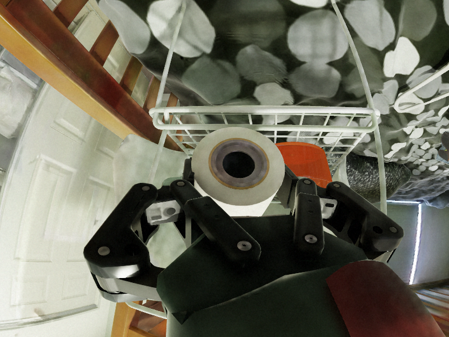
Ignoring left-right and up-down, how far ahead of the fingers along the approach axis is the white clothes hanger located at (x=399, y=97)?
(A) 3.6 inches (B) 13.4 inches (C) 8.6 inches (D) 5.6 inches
D

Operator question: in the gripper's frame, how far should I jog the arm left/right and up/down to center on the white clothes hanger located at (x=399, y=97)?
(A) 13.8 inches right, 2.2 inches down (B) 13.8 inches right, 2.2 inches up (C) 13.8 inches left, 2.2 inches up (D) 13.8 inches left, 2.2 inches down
B

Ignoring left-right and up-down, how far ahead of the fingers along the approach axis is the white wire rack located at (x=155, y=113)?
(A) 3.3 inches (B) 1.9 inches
A

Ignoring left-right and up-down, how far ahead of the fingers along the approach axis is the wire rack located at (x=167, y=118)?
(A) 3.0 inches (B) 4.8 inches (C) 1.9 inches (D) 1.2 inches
A

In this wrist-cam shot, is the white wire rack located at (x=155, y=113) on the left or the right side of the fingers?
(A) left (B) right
A

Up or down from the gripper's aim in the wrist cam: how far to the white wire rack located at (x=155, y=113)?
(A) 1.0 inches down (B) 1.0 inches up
B

